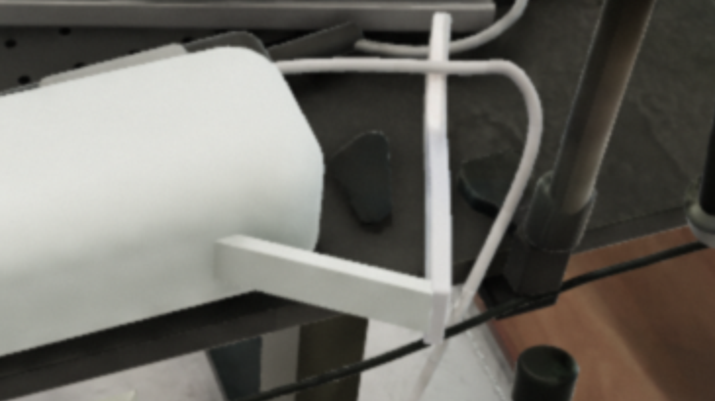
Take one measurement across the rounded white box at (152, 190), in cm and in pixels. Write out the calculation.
Actual size: about 9.4 cm
Edge pixels: (146, 64), (158, 314)
Apparent size = sqrt((158 - 146)^2 + (314 - 64)^2) = 250 px
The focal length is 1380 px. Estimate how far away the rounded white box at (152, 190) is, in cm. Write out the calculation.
Distance from the camera = focal length * actual size / apparent size = 1380 * 9.4 / 250 = 51.9 cm
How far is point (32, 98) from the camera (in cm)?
50.6
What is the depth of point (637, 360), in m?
1.364
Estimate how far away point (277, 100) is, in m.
0.506
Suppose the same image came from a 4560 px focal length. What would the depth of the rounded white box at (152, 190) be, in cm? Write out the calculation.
Distance from the camera = focal length * actual size / apparent size = 4560 * 9.4 / 250 = 171.5 cm
